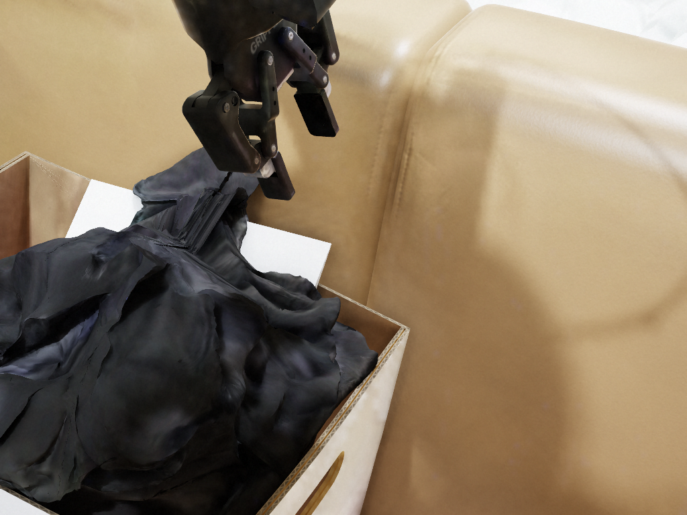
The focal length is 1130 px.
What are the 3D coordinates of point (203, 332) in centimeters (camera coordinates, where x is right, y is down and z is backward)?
(-9.5, 5.1, -77.1)

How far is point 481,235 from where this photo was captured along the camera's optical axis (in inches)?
35.30

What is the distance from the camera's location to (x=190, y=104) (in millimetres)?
676

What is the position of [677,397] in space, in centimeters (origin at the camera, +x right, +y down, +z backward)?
(24.8, 10.4, -84.1)

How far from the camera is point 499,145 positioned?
0.880 metres

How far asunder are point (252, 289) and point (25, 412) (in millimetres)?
228

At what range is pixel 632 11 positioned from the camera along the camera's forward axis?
137.7 centimetres

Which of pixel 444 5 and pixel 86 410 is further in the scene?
pixel 444 5

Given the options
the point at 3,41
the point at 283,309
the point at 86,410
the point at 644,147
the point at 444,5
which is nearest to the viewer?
the point at 86,410

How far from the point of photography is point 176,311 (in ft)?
2.547

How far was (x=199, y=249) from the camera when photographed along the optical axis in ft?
3.061

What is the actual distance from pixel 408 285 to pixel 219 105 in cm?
32.0

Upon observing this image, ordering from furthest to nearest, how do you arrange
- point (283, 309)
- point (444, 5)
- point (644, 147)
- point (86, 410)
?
point (444, 5), point (283, 309), point (644, 147), point (86, 410)

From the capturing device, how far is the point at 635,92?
855 mm

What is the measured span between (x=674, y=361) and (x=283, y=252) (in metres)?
0.323

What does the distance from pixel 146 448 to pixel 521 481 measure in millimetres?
354

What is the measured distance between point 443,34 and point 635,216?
0.235 meters

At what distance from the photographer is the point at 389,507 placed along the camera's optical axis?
39.83 inches

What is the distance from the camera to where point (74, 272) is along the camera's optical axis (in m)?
0.803

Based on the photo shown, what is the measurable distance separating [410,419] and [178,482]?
0.264 m

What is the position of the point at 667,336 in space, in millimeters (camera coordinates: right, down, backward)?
(239, 59, -837)

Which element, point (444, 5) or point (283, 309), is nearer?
point (283, 309)
